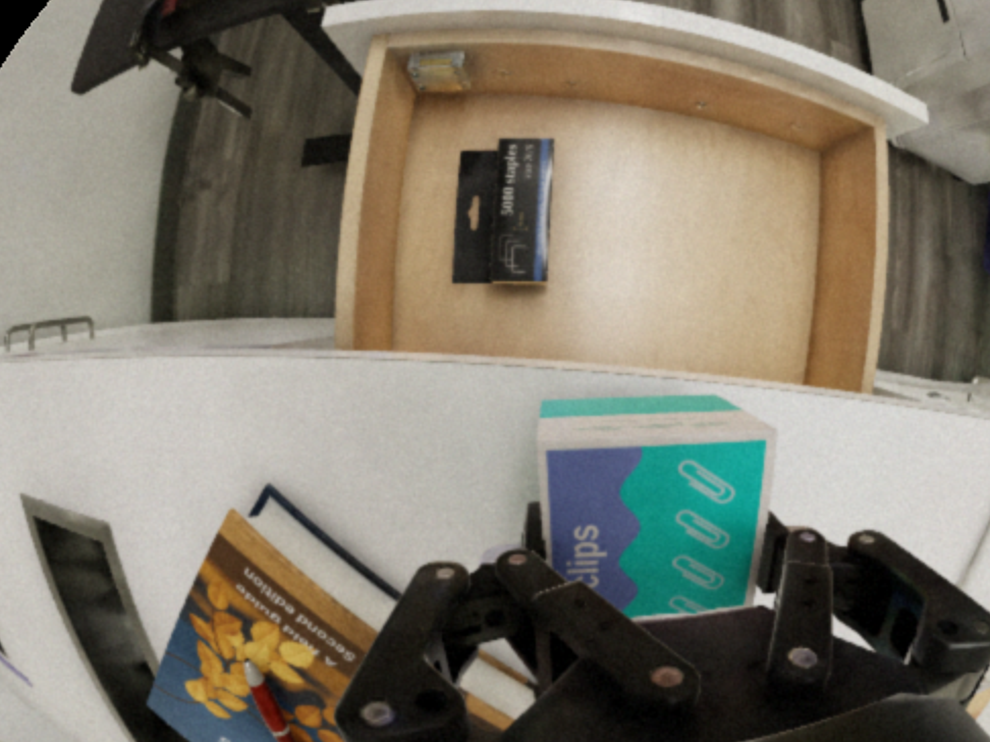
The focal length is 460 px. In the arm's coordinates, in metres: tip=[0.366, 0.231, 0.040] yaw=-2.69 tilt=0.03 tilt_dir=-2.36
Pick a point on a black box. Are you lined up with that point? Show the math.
Black box: at (506, 223)
Where the gripper would land: (629, 494)
Gap right in the image ≈ -0.055 m
Gap up in the image ≈ 0.140 m
Image right, in the arm's axes = (cos(yaw), sin(yaw)) = (cos(-2.69), sin(-2.69)) = (-0.900, -0.436)
Image up, in the arm's axes = (-sin(yaw), cos(yaw)) = (0.436, -0.900)
Move = gap right × image right + gap up × image up = -0.055 × (-0.900, -0.436) + 0.140 × (0.436, -0.900) = (0.111, -0.102) m
New position = tip + move = (0.366, 0.231) + (0.111, -0.102) = (0.477, 0.129) m
Distance to move = √(0.111² + (-0.102)²) = 0.151 m
Lined up (within 0.02 m)? 0.151 ≥ 0.02, so no
